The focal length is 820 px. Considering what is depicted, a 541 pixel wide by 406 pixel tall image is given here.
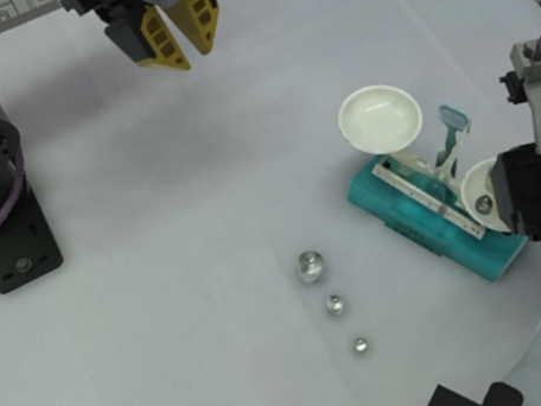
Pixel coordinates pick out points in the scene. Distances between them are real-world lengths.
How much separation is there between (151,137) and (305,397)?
12.35 inches

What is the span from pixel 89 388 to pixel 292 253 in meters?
0.216

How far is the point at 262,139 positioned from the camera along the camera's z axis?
0.820 metres

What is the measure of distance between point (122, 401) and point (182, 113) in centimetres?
30.5

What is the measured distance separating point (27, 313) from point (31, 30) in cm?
34.9

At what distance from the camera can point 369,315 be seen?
28.16 inches

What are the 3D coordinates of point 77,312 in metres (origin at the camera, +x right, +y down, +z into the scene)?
(-0.176, 0.100, 0.742)

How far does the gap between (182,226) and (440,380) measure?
0.277 m

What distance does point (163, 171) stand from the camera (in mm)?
811

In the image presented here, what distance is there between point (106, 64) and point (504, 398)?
2.317 feet

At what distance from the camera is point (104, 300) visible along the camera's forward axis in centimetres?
74.5

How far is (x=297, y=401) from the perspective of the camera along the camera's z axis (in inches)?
26.86

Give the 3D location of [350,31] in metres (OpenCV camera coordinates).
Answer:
(0.086, -0.184, 0.880)

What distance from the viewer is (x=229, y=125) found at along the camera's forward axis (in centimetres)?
83.2

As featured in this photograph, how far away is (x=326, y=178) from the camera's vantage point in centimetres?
79.0

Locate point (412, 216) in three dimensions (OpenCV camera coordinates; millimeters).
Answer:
(127, 12, 736)

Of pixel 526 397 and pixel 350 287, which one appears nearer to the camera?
pixel 526 397

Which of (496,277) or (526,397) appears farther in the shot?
(496,277)

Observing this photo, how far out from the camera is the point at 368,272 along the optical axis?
73.6 cm

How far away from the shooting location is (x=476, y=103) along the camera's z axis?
81.8cm
